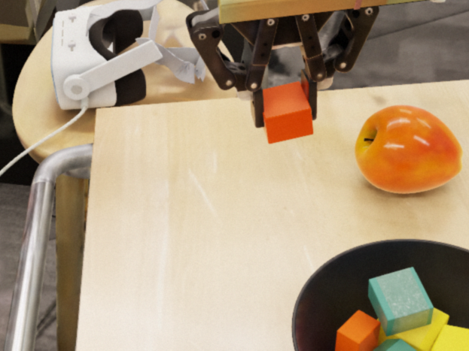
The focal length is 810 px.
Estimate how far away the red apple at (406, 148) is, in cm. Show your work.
Physical size ~ 8.9 cm
Edge pixels: (354, 148), (462, 148)
Size in pixels = 462 - 354 = 108 px
Distance = focal length * physical size / size in pixels = 810 * 8.9 / 108 = 66.8 cm
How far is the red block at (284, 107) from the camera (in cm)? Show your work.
Physical size ~ 4.4 cm
Edge pixels: (279, 85), (291, 138)
Size in pixels = sqrt((291 - 279)**2 + (138 - 85)**2) = 54 px
Distance = focal length * physical size / size in pixels = 810 * 4.4 / 54 = 66.0 cm
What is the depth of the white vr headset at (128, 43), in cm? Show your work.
Physical size ~ 13.1 cm
Edge pixels: (118, 0), (143, 99)
Size in pixels = sqrt((143 - 118)**2 + (99 - 0)**2) = 102 px
Distance = focal length * physical size / size in pixels = 810 * 13.1 / 102 = 104.0 cm
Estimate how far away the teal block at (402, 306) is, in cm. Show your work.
Physical size ~ 4.0 cm
Edge pixels: (391, 272), (410, 329)
Size in pixels = sqrt((410 - 391)**2 + (329 - 272)**2) = 60 px
Distance = focal length * physical size / size in pixels = 810 * 4.0 / 60 = 54.0 cm
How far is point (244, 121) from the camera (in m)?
0.827
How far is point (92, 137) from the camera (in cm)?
100.4
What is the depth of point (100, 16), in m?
1.012
